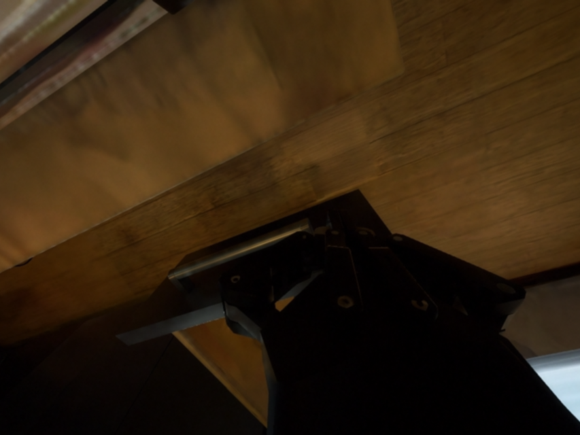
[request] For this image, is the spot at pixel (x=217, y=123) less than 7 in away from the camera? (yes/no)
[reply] Yes.
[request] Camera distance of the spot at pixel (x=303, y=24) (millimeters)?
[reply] 93 mm.
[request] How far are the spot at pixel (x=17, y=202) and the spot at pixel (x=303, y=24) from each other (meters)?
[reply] 0.202 m.
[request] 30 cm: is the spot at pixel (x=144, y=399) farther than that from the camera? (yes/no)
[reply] Yes.
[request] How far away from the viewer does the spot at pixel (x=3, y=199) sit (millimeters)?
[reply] 142 mm.
